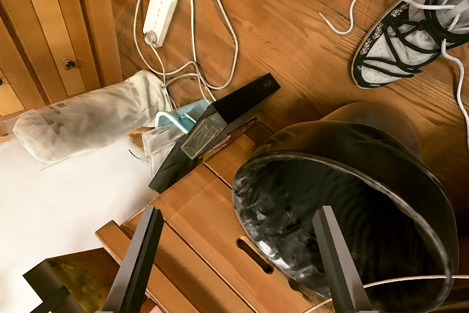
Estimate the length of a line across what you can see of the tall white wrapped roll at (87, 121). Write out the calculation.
Actual span ≈ 16.9 cm
Edges: (78, 95), (98, 149)
Span in pixels = √((98 - 78)² + (149 - 95)²) = 58 px
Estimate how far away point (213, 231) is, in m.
0.413
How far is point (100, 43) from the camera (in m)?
0.814
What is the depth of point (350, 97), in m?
0.452
